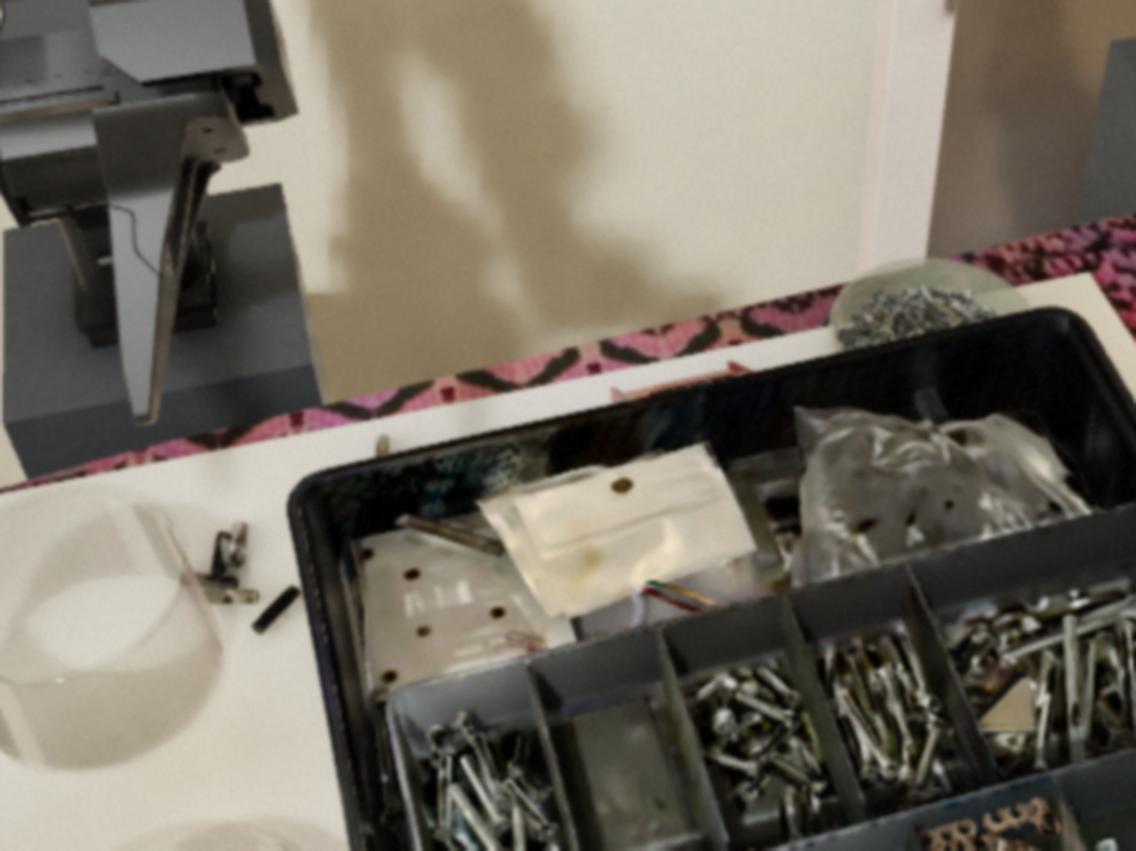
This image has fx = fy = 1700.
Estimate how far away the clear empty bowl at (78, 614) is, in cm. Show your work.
True span ≈ 10.6 cm
Opposite edges: (105, 484), (105, 770)
Apparent span = 770 − 484 = 286 px
Distance from the camera = focal length × true span / apparent span = 1700 × 10.6 / 286 = 63.0 cm
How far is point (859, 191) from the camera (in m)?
1.57
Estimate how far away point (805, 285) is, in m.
1.64
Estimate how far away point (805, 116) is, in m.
1.49
